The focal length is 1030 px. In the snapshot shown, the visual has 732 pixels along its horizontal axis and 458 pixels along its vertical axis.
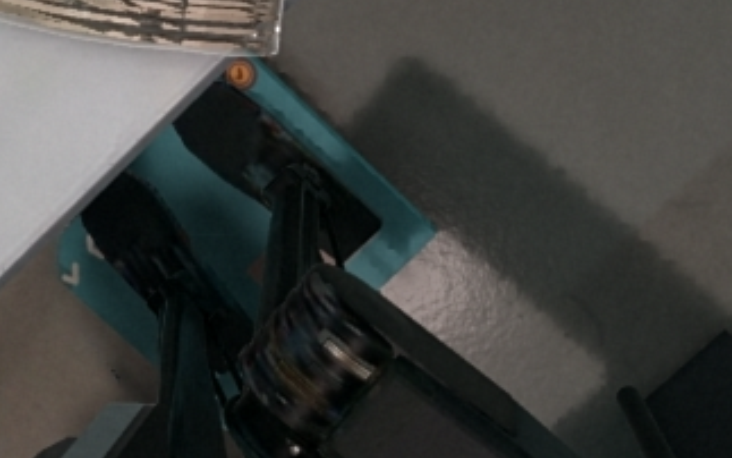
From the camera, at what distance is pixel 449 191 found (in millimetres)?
1173

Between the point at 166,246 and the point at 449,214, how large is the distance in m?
0.315

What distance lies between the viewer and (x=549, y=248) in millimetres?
1171

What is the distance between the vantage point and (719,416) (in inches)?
39.15

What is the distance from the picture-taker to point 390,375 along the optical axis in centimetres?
64.2

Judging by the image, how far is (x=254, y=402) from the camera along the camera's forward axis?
68.9cm

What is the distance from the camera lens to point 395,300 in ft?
3.928

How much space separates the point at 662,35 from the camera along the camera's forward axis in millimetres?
1126

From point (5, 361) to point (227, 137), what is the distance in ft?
1.314

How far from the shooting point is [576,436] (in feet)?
3.935

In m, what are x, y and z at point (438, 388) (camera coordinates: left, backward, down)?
(-0.046, -0.645, 0.101)

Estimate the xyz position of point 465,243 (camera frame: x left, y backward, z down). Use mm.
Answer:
(-115, -1180, 17)

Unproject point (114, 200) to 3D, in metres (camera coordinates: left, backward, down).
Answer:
(0.270, -1.144, -0.030)

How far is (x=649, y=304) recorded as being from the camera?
116.9 cm

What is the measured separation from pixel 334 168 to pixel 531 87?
0.237 m

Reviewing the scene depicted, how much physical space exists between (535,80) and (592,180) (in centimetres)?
12.9

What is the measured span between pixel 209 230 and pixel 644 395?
536 millimetres
